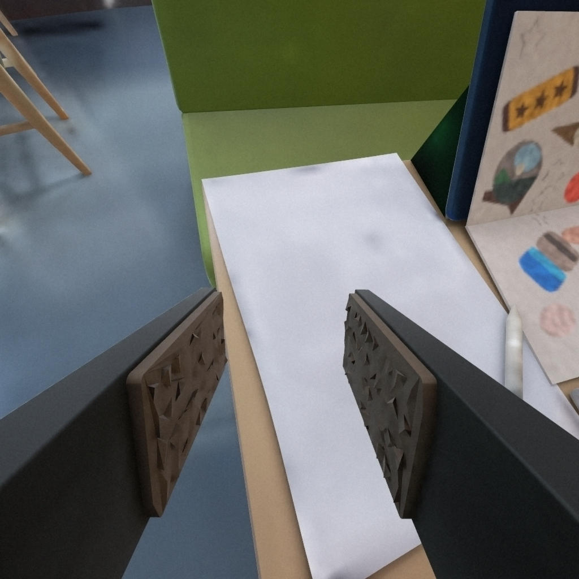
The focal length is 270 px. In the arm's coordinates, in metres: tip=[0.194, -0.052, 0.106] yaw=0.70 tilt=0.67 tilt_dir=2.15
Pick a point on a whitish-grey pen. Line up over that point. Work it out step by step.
Whitish-grey pen: pixel (516, 361)
Where the gripper would land: (269, 373)
Offset right in the image: about 0.182 m
Offset up in the image: about 0.013 m
Image right, in the arm's axes = (cos(yaw), sin(yaw)) = (cos(0.70), sin(0.70)) = (0.765, 0.644)
Image up, in the arm's axes = (-sin(yaw), cos(yaw)) = (-0.644, 0.765)
Move = offset right * image right + offset up * image up = 0.182 * (0.765, 0.644) + 0.013 * (-0.644, 0.765) = (0.131, 0.127) m
Target = tip + move = (0.194, -0.052) + (0.131, 0.127) = (0.325, 0.075) m
Length of the move = sqrt(0.131^2 + 0.127^2) = 0.182 m
Lined up to begin with (within 0.02 m)? 0.182 >= 0.02, so no
